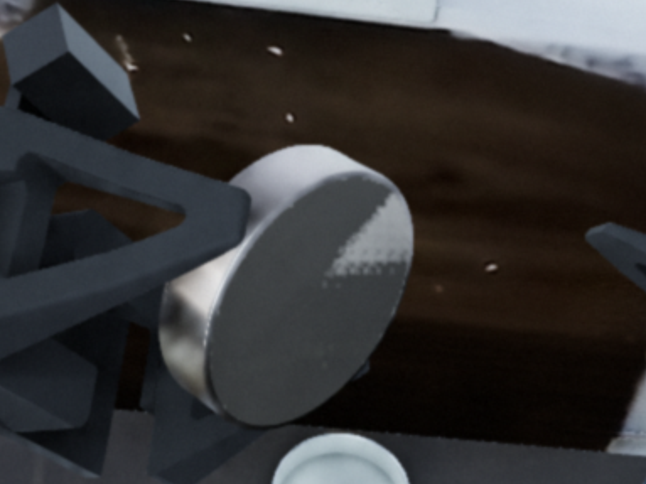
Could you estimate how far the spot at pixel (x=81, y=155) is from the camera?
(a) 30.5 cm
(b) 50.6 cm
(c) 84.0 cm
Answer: a
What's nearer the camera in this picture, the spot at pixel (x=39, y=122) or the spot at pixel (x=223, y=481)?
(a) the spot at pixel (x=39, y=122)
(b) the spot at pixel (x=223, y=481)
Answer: a
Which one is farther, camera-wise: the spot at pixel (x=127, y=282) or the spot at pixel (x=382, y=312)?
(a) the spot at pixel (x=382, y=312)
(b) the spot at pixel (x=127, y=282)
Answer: a
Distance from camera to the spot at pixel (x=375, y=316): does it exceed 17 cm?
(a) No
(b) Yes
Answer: b
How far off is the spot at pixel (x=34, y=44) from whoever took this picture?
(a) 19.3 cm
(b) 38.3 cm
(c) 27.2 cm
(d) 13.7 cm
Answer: b
